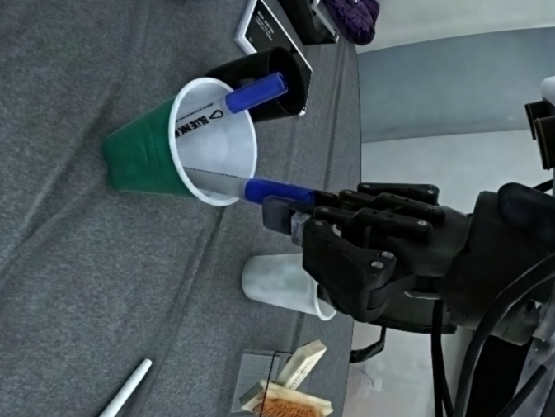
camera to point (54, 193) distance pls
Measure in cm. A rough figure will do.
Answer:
Somewhere near 27 centimeters.
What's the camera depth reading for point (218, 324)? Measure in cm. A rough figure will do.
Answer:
It's about 44 centimeters away.
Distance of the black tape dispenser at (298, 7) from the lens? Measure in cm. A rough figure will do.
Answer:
Maybe 60 centimeters.
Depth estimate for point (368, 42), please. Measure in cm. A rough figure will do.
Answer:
Roughly 90 centimeters.
